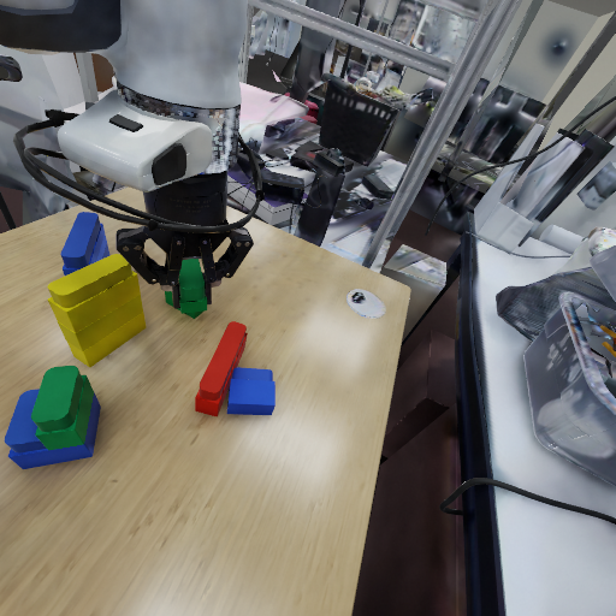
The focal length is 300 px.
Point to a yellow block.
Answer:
(99, 286)

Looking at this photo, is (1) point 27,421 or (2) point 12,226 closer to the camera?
(1) point 27,421

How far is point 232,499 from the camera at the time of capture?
352 millimetres

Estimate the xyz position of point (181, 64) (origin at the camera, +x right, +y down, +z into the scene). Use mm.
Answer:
(-80, -153, 189)

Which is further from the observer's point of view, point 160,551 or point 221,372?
point 221,372

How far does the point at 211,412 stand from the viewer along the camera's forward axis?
1.335 feet

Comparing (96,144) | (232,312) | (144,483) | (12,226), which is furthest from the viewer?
(12,226)

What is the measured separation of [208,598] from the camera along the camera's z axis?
11.45 inches

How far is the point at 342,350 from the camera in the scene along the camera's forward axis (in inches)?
22.02

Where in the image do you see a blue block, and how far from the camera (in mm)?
[27, 456], 306 mm

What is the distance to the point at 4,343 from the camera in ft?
1.348

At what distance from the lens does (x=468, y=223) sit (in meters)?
1.040

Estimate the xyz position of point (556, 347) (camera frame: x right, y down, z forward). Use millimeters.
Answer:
(393, 62, 475)

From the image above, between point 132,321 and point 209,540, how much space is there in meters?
0.305

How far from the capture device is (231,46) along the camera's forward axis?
7.82 inches

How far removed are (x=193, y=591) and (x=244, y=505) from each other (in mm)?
83

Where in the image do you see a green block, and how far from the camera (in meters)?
(58, 427), 0.287 meters

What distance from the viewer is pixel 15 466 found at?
323mm

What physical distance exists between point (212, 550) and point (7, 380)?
329mm

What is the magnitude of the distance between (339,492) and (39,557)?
0.312m
